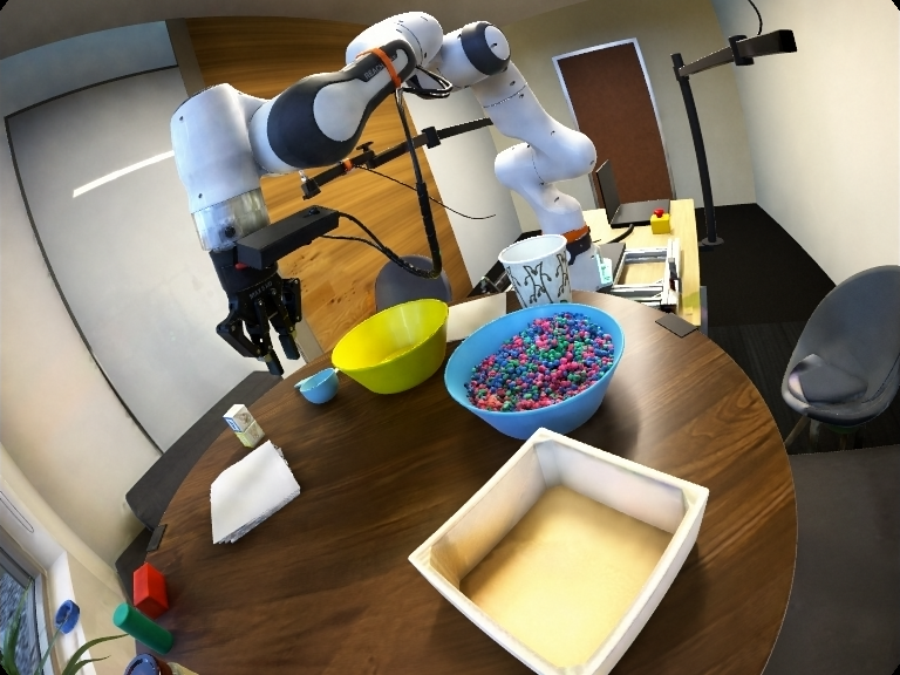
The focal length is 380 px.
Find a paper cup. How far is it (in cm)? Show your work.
Position in the image: (527, 271)
Edge pixels: (507, 275), (568, 267)
Size in the image = √((568 − 507)² + (275 − 267)²) = 62 px
True size ≈ 7.5 cm
Distance = focal length × true size / size in the image = 380 × 7.5 / 62 = 46.0 cm
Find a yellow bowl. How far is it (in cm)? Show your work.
Position in the image: (404, 360)
Edge pixels: (346, 374), (447, 324)
Size in the image = √((447 − 346)² + (374 − 324)²) = 113 px
True size ≈ 14.1 cm
Distance = focal length × true size / size in the image = 380 × 14.1 / 113 = 47.4 cm
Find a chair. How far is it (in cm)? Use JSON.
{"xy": [840, 343], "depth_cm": 74.7}
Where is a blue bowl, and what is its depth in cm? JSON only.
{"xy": [559, 423], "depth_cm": 30.5}
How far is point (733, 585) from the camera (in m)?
0.157
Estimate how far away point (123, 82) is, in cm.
105.0
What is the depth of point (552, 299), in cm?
45.1
